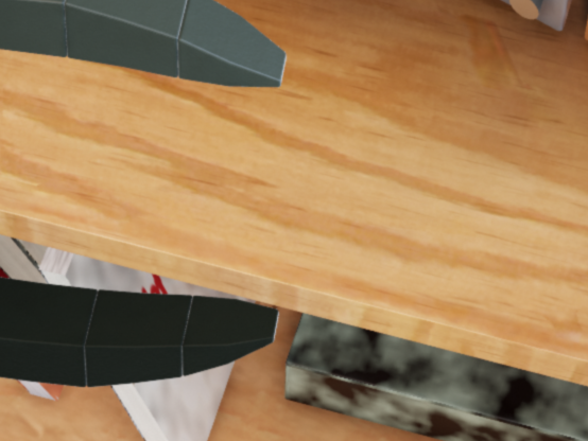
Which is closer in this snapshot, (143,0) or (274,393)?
(143,0)

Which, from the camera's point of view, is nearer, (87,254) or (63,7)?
(63,7)

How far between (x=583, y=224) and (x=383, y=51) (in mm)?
134

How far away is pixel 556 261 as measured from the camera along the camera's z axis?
48.43 inches

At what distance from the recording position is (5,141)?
1.26 meters

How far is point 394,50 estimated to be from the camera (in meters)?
1.29

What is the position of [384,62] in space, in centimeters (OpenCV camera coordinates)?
(4.4, -7.7, 128.9)

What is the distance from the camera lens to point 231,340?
2.025ft

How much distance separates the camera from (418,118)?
4.172 feet

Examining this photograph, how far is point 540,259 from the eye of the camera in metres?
1.23

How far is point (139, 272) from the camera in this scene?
4.823 ft

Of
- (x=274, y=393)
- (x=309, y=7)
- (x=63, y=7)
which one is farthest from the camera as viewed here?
(x=274, y=393)

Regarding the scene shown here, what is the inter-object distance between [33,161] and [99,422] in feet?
1.14

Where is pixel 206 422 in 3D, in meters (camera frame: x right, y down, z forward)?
(-0.051, 0.118, 1.561)

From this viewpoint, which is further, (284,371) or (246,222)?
(284,371)

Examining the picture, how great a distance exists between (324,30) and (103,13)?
2.501 feet

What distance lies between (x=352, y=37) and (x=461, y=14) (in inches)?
2.18

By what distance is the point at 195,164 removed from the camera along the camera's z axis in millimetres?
1255

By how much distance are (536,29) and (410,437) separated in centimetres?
35.1

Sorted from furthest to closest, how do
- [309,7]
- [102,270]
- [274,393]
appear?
[274,393] → [102,270] → [309,7]

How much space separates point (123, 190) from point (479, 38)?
7.58 inches

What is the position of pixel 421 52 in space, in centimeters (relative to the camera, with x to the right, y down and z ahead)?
(6.2, -8.2, 129.3)

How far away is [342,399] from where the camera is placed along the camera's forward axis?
1558 mm
